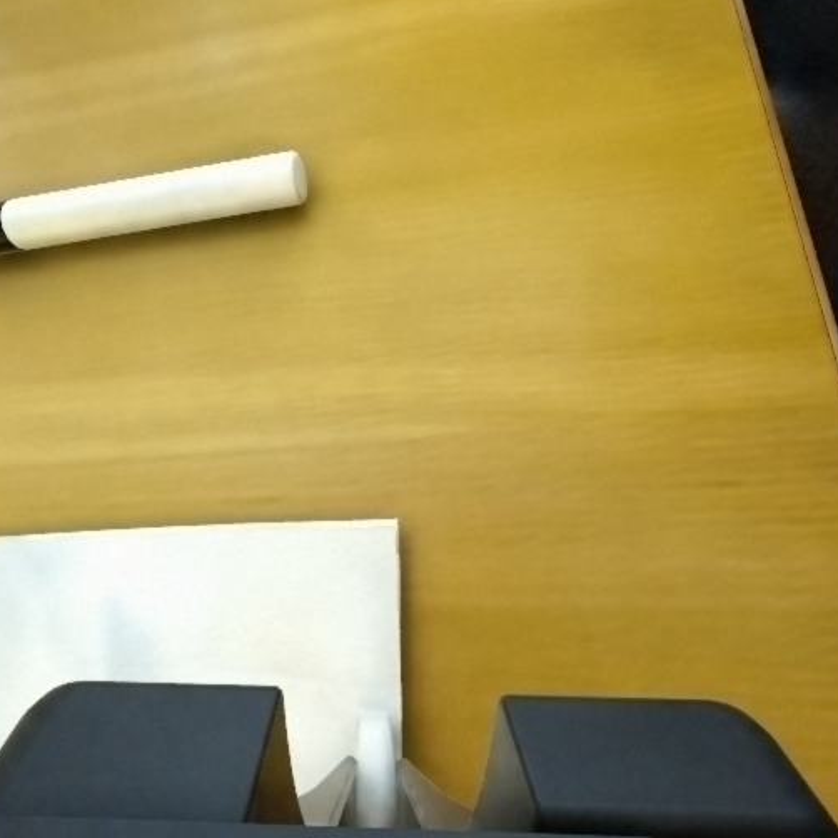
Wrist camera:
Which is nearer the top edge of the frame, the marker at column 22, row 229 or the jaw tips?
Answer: the marker at column 22, row 229
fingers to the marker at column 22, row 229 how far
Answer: around 19.8 centimetres
